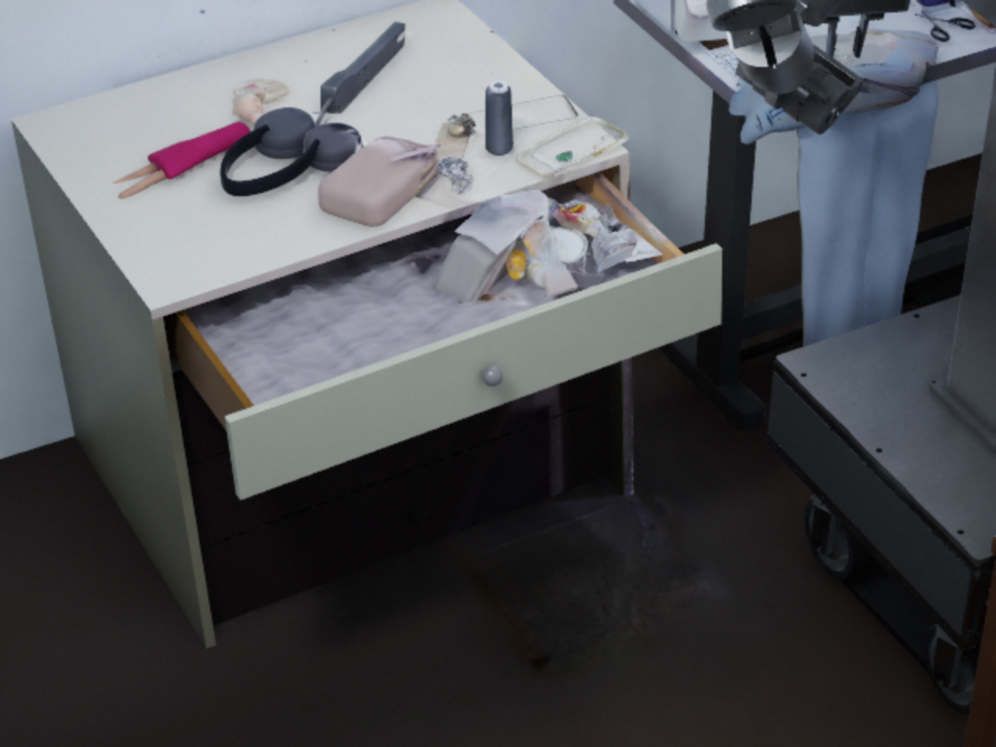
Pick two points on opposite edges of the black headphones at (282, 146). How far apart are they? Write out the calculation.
Real size ≈ 20.9 cm
Endpoints: (221, 165), (351, 126)
Size in the image = √((351 − 221)² + (165 − 126)²) = 136 px
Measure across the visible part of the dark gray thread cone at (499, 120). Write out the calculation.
Real size ≈ 11.5 cm
Endpoints: (499, 80), (499, 155)
Size in the image = 155 − 80 = 75 px
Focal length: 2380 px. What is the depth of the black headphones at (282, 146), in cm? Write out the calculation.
Depth = focal length × real size / size in the image = 2380 × 20.9 / 136 = 365.8 cm
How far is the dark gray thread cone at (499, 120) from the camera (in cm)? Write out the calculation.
Depth = focal length × real size / size in the image = 2380 × 11.5 / 75 = 364.9 cm
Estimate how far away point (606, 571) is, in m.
3.883
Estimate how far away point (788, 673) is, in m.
3.701
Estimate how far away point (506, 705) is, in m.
3.647
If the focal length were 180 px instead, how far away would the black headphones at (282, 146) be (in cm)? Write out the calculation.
Depth = focal length × real size / size in the image = 180 × 20.9 / 136 = 27.7 cm
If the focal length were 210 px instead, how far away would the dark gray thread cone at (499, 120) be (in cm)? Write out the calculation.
Depth = focal length × real size / size in the image = 210 × 11.5 / 75 = 32.2 cm
